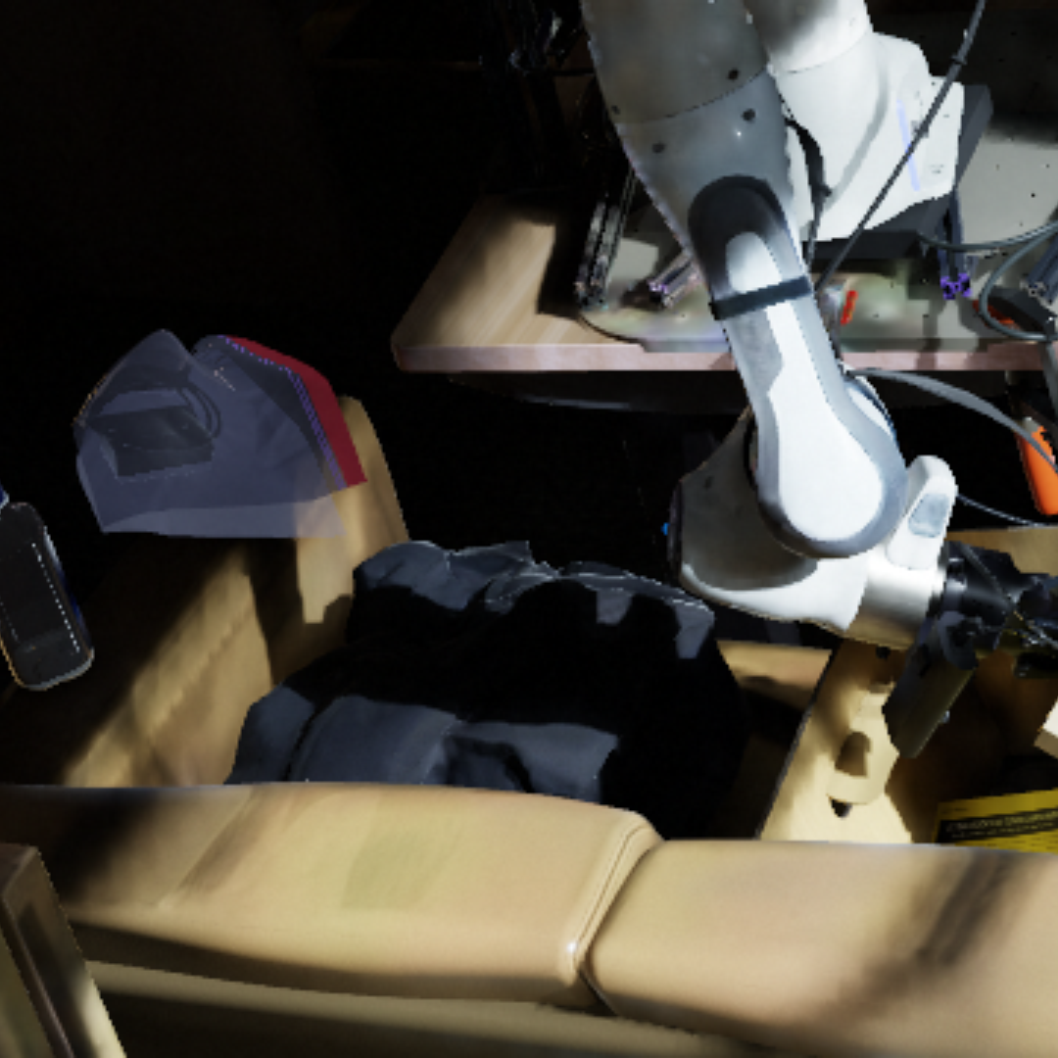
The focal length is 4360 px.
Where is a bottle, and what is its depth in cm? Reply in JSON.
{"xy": [45, 624], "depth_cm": 326.2}
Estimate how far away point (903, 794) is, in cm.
311.1
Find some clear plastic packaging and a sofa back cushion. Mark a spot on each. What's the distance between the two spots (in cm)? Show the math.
Clear plastic packaging: pixel (157, 427), depth: about 337.7 cm
Sofa back cushion: pixel (213, 859), depth: about 281.7 cm
Difference in the image plane: about 29.7 cm
Depth difference = 337.7 - 281.7 = 56.0 cm
Total distance = sqrt(difference in the image plane^2 + depth difference^2) = sqrt(29.7^2 + 56.0^2) = 63.4 cm
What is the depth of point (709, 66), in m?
2.801
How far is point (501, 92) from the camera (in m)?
3.562
